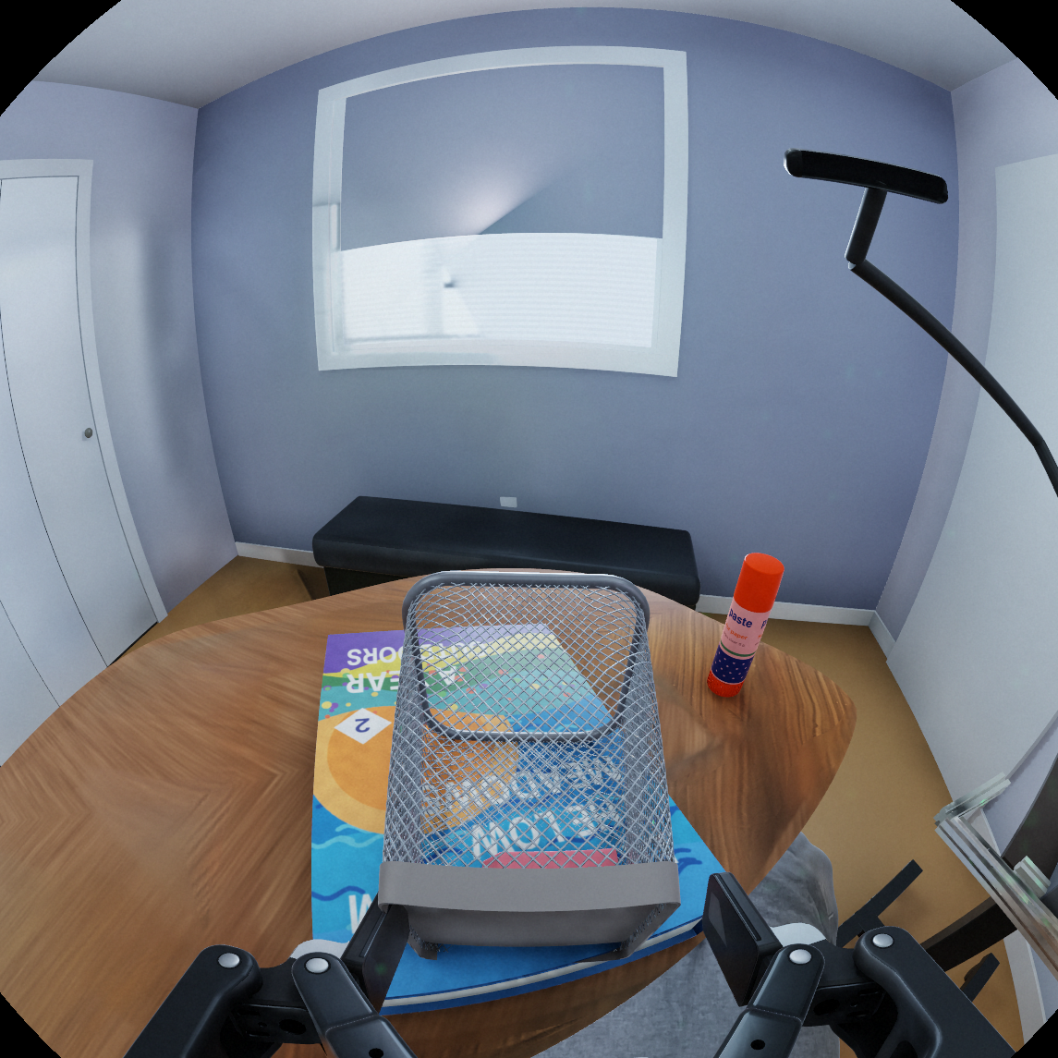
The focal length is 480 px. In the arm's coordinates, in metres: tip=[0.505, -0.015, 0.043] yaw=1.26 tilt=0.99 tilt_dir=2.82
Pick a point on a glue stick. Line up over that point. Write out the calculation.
Glue stick: at (753, 619)
Where the gripper would land: (545, 922)
Offset right in the image ≈ 0.135 m
Offset up in the image ≈ 0.169 m
Image right, in the arm's axes = (cos(yaw), sin(yaw)) = (cos(1.26), sin(1.26)) = (0.306, 0.952)
Image up, in the arm's axes = (-sin(yaw), cos(yaw)) = (-0.952, 0.306)
Move = offset right * image right + offset up * image up = 0.135 * (0.306, 0.952) + 0.169 * (-0.952, 0.306) = (-0.120, 0.180) m
Target = tip + move = (0.505, -0.015) + (-0.120, 0.180) = (0.385, 0.165) m
Length of the move = sqrt((-0.120)^2 + 0.180^2) = 0.216 m
Lined up before moving (within 0.02 m)? 0.216 >= 0.02, so no
